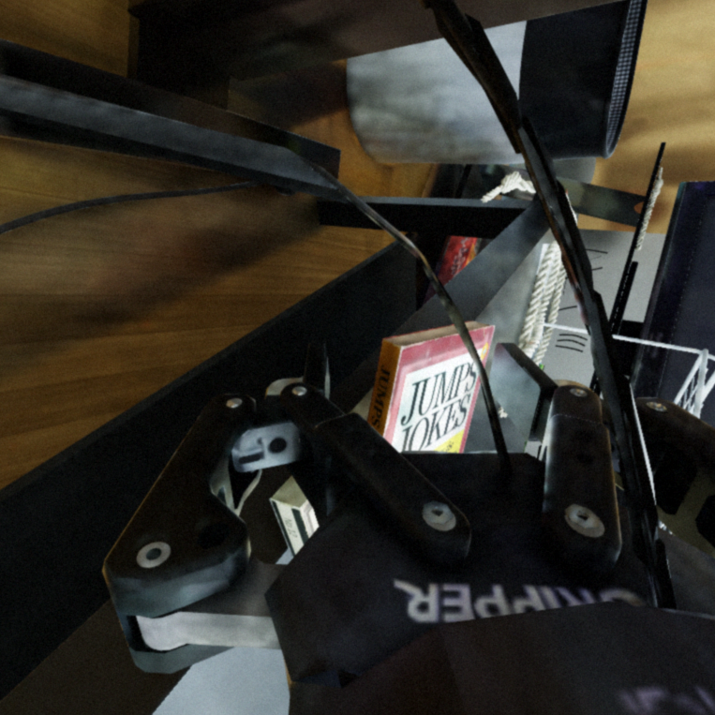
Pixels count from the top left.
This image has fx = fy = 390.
<question>Tell me the distance from the viewpoint to the beige rope seen at x=533, y=339. In cm, please.</question>
<answer>51 cm.</answer>
<question>Tell me by how much the black cable seen at x=70, y=207 is farther from the camera than the spot at pixel x=379, y=492. In cm, please.</question>
<answer>35 cm.</answer>
<question>Tell me the distance from the viewpoint to the white wire rack seen at x=696, y=409. In cm, please.</question>
<answer>46 cm.</answer>
<question>distance camera the spot at pixel x=487, y=401
In cm, please.</question>
<answer>9 cm.</answer>
